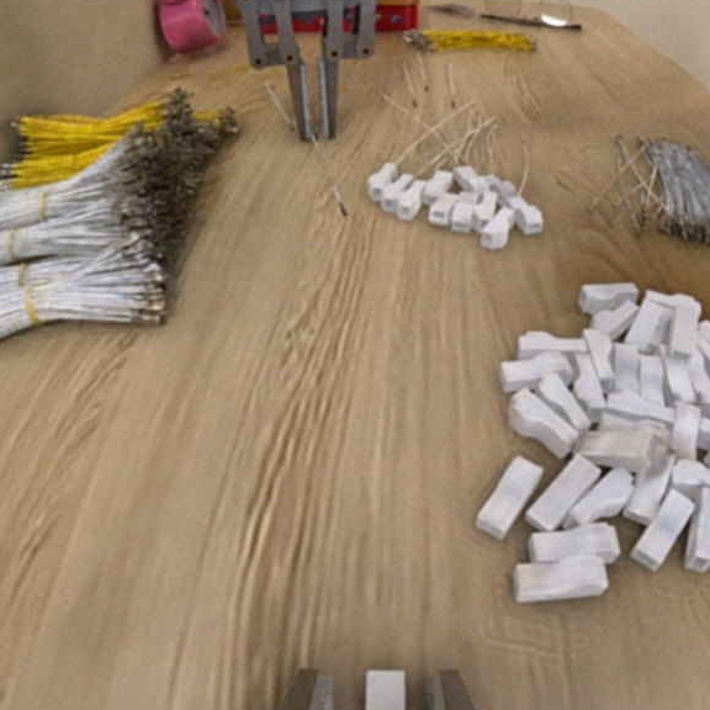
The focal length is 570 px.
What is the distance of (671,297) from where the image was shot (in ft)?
0.74

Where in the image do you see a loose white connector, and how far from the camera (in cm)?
(623, 451), 16.6 cm

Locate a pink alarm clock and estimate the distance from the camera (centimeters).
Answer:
[189,27], 52.2 centimeters

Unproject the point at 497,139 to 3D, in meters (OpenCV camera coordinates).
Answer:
(0.099, -0.150, 0.367)

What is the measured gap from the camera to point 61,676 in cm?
13.7

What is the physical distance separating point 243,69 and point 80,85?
0.17 m

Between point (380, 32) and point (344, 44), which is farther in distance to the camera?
point (380, 32)

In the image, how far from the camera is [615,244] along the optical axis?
274 millimetres

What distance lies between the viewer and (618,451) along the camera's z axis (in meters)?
0.17

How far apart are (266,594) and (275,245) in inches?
7.04

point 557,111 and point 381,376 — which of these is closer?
point 381,376

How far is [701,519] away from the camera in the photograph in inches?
5.98

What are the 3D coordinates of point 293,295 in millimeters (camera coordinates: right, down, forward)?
(-28, -27, 255)

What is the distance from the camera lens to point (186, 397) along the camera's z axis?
21.5 cm

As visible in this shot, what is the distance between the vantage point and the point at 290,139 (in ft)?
1.24

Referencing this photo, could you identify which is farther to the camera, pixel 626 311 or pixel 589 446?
pixel 626 311

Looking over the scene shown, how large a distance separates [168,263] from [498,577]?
21.6 centimetres

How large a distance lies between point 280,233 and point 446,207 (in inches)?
3.46

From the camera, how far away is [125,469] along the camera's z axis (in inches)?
7.54
